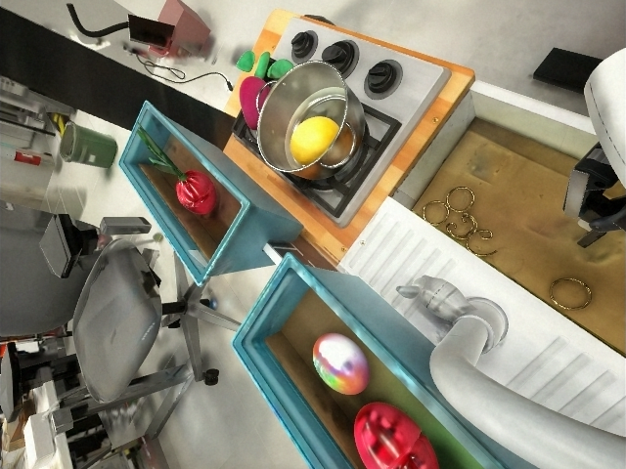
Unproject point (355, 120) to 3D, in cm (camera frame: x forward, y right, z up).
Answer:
(31.5, 4.7, 12.5)

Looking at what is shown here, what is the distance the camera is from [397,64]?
0.351 metres

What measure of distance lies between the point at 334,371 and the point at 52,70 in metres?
0.463

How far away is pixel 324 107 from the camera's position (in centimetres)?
38.4

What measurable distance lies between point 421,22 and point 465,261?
998 mm

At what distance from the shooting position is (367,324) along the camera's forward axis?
201mm

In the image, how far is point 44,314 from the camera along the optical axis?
1038 mm

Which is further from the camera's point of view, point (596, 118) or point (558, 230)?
point (558, 230)

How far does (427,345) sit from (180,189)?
0.299 m

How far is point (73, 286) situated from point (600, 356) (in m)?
1.408

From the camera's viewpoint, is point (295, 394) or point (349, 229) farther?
point (349, 229)

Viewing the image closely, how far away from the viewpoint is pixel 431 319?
12.41 inches

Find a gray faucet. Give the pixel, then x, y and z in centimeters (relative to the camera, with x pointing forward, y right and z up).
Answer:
[565,439], at (9.0, 7.9, -6.4)

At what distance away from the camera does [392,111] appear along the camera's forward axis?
1.150 feet

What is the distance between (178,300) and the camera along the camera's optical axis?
51.42 inches

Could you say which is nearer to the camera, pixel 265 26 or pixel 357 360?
pixel 357 360

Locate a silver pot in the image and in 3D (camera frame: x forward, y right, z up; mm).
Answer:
[330,98], at (379, 23, 180)

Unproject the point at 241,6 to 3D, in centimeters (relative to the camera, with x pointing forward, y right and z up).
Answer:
(152.6, -38.2, 121.2)

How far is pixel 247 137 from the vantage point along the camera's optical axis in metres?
0.499

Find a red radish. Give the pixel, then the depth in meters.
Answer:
(202, 201), 0.324 meters
